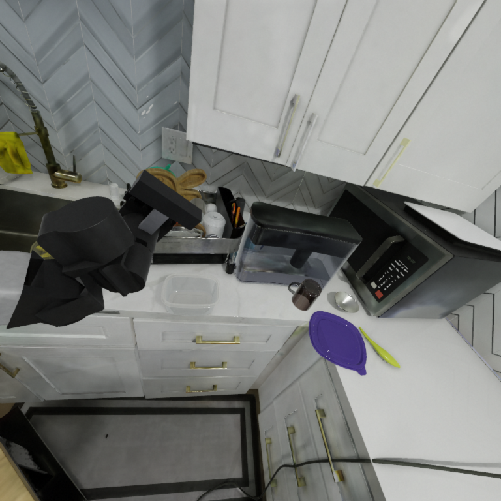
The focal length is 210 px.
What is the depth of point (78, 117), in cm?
77.4
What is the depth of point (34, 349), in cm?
63.9
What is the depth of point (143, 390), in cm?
99.1
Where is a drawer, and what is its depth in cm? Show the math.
Pixel: (166, 385)
Edge pixels: (143, 387), (251, 385)
Size in the image = √((251 - 143)² + (387 - 385)²) = 108 px
Physical size ≈ 52.3 cm
Depth = focal length × physical size / size in the image = 210 × 52.3 / 108 = 101.7 cm
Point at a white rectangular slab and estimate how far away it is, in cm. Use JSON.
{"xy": [439, 218], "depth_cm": 71.6}
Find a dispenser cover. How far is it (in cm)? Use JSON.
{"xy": [295, 224], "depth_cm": 60.1}
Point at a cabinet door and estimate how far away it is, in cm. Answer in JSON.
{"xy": [373, 44], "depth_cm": 47.5}
